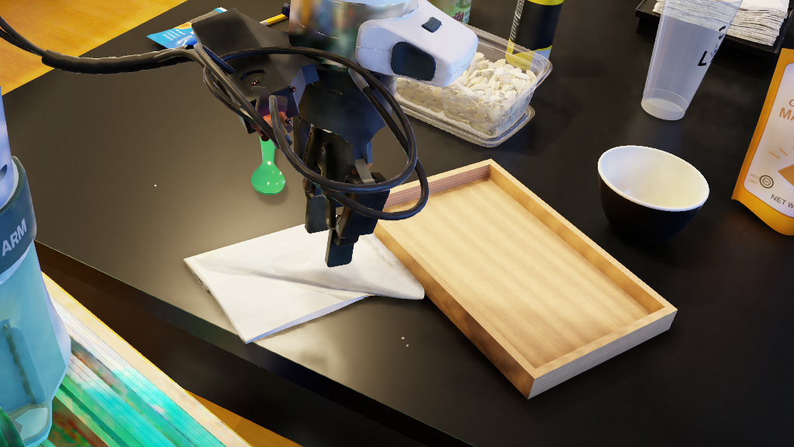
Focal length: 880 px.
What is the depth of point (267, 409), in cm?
78.6
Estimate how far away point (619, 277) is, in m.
0.85
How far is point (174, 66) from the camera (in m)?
1.09
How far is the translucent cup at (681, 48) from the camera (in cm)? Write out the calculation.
Physical size ~ 7.5 cm
Opposite edges: (656, 36), (710, 64)
Size in the image = sqrt((710 - 656)**2 + (64 - 36)**2) = 61 px
Depth = focal length * physical size / size in the image = 880 * 7.5 / 61 = 108.2 cm
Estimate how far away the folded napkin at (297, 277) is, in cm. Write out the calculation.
Physical size ~ 17.5 cm
Opposite edges: (214, 299), (392, 254)
Size in the image = sqrt((392 - 214)**2 + (299 - 254)**2) = 184 px
Depth = focal length * physical size / size in the image = 880 * 17.5 / 184 = 83.7 cm
